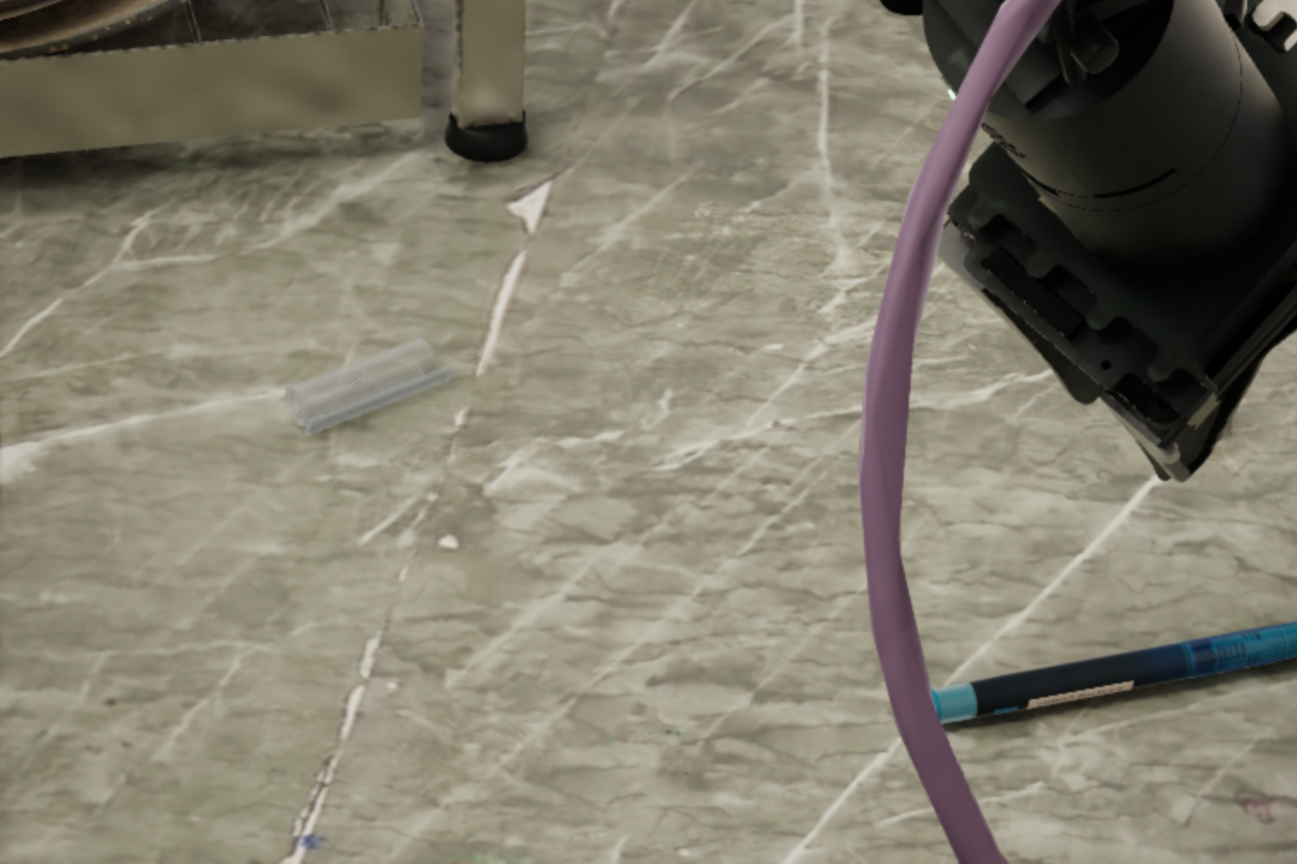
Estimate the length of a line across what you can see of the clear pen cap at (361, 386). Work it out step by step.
Real span ≈ 4.4 cm
Edge pixels: (288, 414), (436, 359)
Apparent span = √((436 − 288)² + (414 − 359)²) = 158 px
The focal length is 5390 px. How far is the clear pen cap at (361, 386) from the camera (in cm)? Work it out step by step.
Depth = focal length × real span / apparent span = 5390 × 4.4 / 158 = 150.1 cm
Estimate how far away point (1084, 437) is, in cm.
150.0
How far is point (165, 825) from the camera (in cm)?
133.8
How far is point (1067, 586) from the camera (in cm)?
144.4
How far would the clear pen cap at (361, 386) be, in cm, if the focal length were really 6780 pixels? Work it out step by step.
Depth = focal length × real span / apparent span = 6780 × 4.4 / 158 = 188.8 cm
